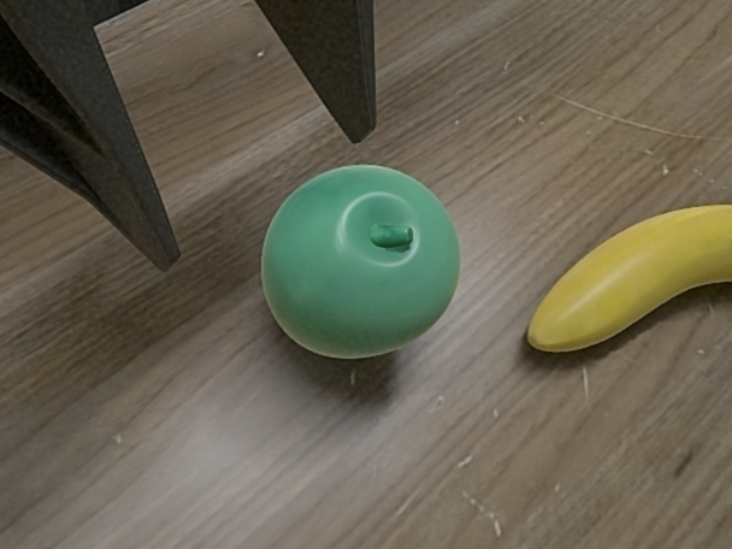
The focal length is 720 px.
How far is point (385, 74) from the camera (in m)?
0.369
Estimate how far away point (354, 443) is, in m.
0.277
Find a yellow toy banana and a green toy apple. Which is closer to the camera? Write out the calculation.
Yellow toy banana: at (668, 251), depth ≈ 29.0 cm
Green toy apple: at (322, 266), depth ≈ 23.1 cm
Comparison: 23.1 < 29.0
Closer to the camera: green toy apple
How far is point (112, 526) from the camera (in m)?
0.255
